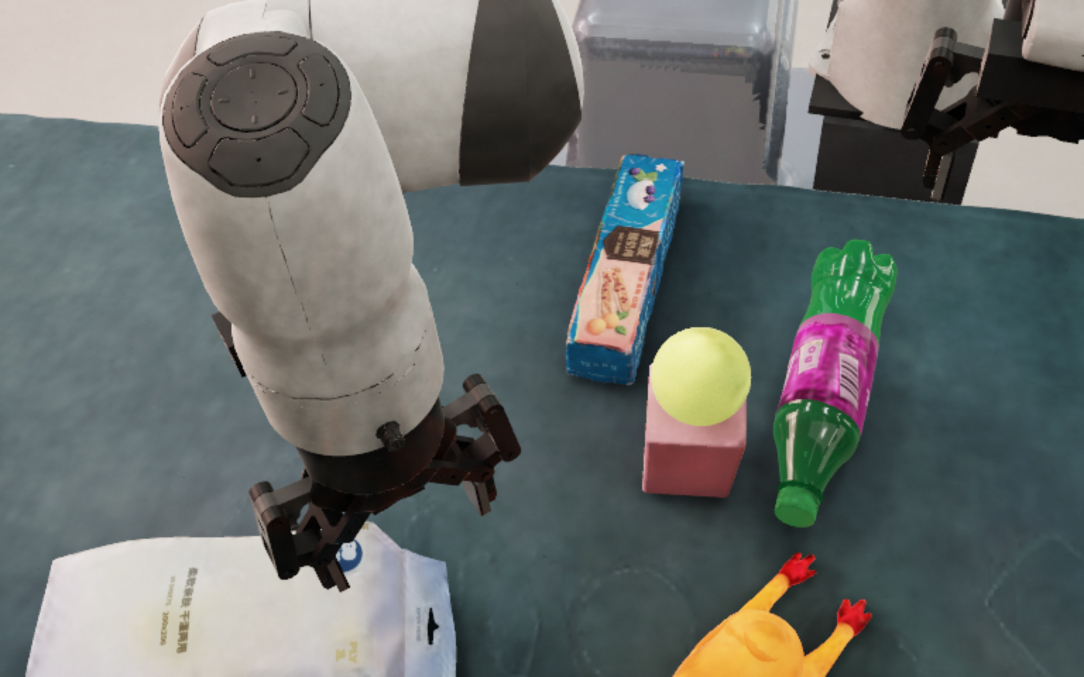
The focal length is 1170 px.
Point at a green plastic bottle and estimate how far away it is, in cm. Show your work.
Location: (817, 356)
Opposite edges: (790, 358), (873, 379)
Size in pixels = sqrt((873 - 790)^2 + (379 - 358)^2) = 86 px
Real size: about 6.1 cm
Depth = focal length * real size / size in pixels = 1170 * 6.1 / 86 = 83.0 cm
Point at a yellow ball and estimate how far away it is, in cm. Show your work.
Location: (692, 377)
Opposite edges: (651, 376), (750, 376)
Size in pixels = 750 - 651 = 99 px
Real size: about 6.6 cm
Depth = focal length * real size / size in pixels = 1170 * 6.6 / 99 = 78.0 cm
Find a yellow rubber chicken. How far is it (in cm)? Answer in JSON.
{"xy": [762, 639], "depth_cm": 69.8}
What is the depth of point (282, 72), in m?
0.426
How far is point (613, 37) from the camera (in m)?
1.157
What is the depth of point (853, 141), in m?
1.097
